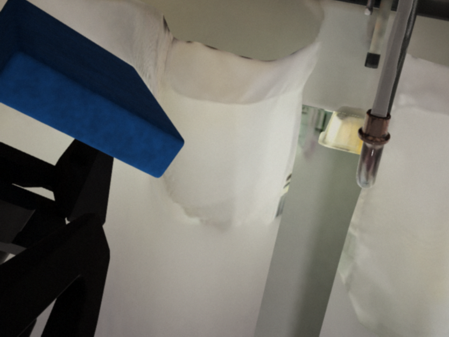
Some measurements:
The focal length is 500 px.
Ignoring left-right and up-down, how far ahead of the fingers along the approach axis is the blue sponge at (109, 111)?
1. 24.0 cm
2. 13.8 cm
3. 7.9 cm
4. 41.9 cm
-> 3
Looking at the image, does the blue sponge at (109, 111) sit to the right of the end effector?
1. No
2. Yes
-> 1
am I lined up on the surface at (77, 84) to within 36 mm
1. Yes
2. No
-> 2
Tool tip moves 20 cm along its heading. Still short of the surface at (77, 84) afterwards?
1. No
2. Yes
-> 1
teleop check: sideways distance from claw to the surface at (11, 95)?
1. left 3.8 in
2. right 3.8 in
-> 1
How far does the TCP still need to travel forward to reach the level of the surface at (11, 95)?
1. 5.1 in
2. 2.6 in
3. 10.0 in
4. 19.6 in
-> 2
